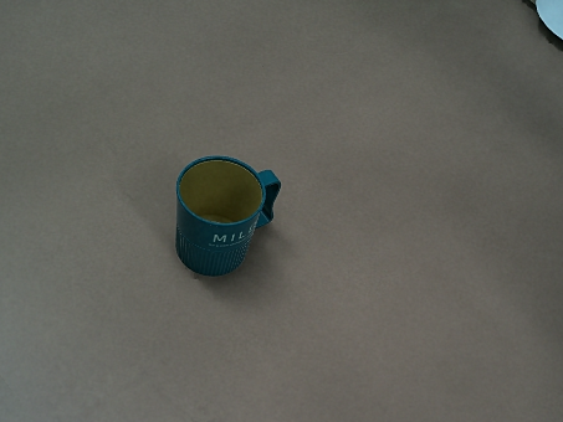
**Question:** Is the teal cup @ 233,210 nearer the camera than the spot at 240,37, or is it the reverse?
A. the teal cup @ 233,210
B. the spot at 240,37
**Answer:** A.

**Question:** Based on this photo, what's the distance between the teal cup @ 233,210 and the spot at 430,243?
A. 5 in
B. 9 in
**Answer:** B.

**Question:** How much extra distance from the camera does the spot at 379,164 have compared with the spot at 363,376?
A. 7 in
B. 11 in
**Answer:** A.

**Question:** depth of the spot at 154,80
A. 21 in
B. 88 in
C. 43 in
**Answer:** C.

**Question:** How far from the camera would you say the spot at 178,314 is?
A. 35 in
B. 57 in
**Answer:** A.

